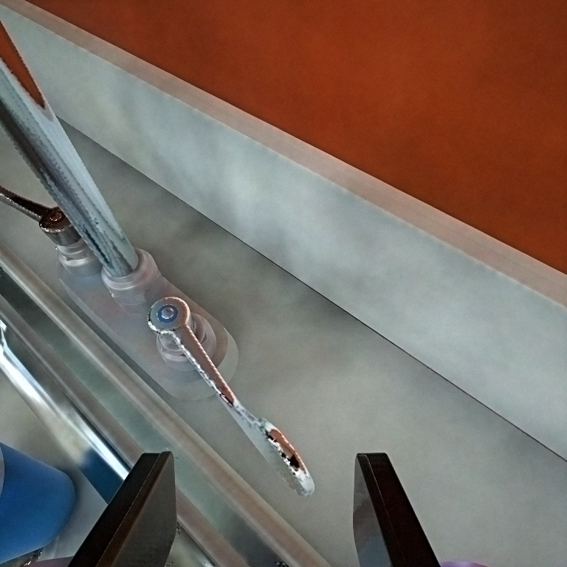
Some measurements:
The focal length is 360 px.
forward end effector travel left to the faucet spout at pixel (29,139) (cm): 5.2
the spot at pixel (39,215) left-right relation to gripper: left
the spot at pixel (102,6) horizontal side vs hand: left
the faucet handle at pixel (266,439) along-axis offset from the gripper tips (cm): 2.5
